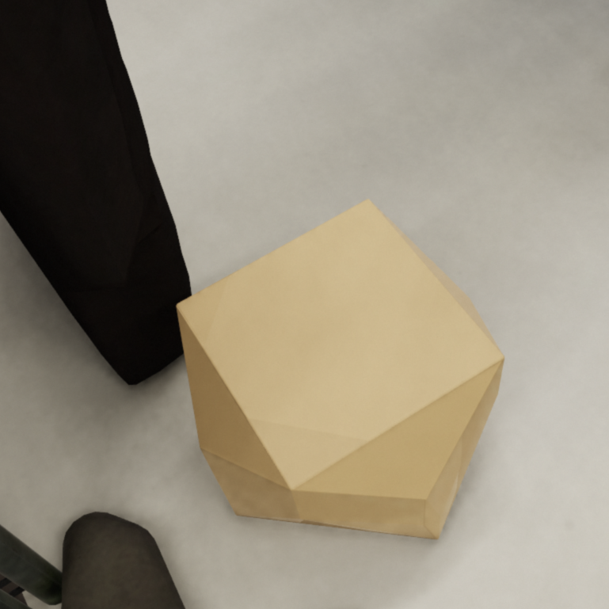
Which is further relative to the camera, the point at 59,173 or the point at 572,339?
the point at 572,339

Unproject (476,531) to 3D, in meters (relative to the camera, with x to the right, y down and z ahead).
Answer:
(0.144, 0.190, 0.700)

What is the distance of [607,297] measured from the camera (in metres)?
0.809

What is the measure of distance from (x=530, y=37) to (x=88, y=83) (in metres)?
0.728

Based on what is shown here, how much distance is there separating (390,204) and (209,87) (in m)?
0.289

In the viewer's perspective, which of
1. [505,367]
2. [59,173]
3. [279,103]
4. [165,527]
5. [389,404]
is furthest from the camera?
[279,103]

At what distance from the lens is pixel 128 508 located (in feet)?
2.445

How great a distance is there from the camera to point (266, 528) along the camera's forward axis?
0.721m

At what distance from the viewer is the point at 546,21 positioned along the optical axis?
102.8 cm

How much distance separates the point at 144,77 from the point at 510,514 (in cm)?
68.3

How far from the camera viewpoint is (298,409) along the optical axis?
22.91 inches

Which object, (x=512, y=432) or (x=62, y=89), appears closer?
(x=62, y=89)

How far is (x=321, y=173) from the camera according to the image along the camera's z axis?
0.935 metres

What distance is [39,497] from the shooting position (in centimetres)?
76.0

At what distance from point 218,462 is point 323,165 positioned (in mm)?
421

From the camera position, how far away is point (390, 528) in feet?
2.125

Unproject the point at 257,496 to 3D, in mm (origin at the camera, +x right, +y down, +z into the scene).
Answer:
(-35, 142, 623)
